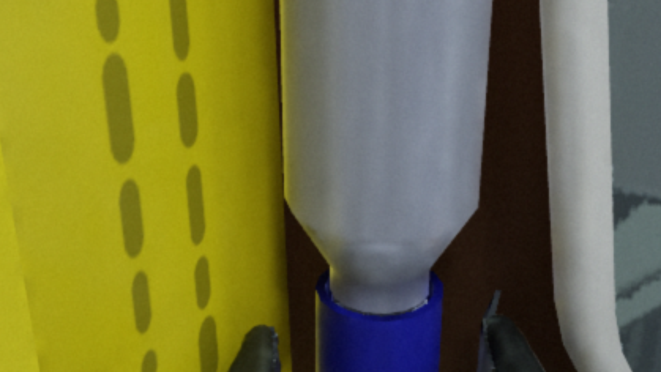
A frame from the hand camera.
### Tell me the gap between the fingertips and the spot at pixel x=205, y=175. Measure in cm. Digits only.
3.6

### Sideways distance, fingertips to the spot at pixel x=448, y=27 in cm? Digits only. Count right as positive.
0.7

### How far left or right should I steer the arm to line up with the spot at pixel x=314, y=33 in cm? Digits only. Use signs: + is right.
-0.7

